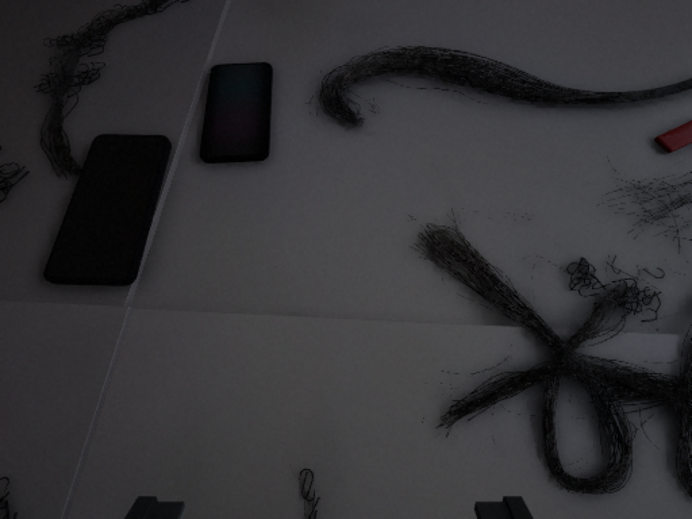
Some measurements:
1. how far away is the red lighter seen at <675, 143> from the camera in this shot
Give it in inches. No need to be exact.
approx. 14in
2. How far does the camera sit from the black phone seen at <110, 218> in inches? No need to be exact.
approx. 13in
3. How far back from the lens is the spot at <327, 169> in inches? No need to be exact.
approx. 15in
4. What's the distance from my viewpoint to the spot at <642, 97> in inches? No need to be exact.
approx. 15in
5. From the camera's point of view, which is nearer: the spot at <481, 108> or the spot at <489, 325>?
the spot at <489, 325>
